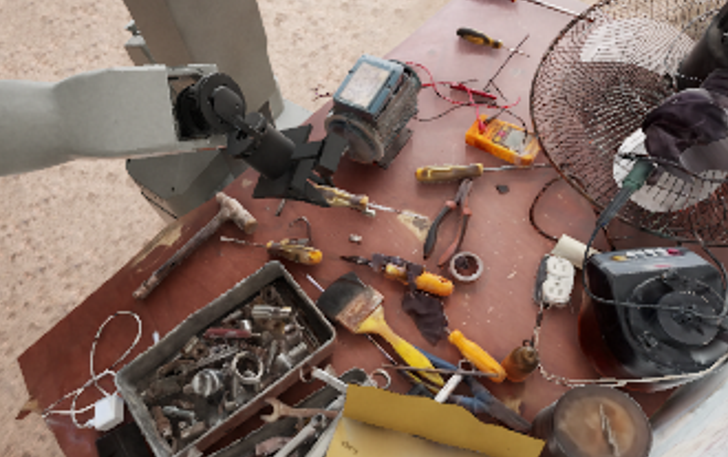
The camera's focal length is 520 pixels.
**Question:** Let me check the distance from the dark purple cloth at x=718, y=133 to the surface at x=49, y=272. Give it in centimetres. Just the number.
**Answer:** 179.8

**Question:** Estimate the real-world distance between the surface at x=446, y=20 and the surface at x=243, y=199. Give it in centimetres. Just the number.
**Answer:** 50.7

**Question:** Tell me how far into the scene the dark purple cloth at x=718, y=133 sits, measured from the camera. Give it in centimetres. Just the number.
**Answer:** 68.6

**Question:** How far apart are the surface at x=221, y=51 and the surface at x=495, y=151 in real space, point to point, in centimetres? Just the number.
**Answer:** 52.9

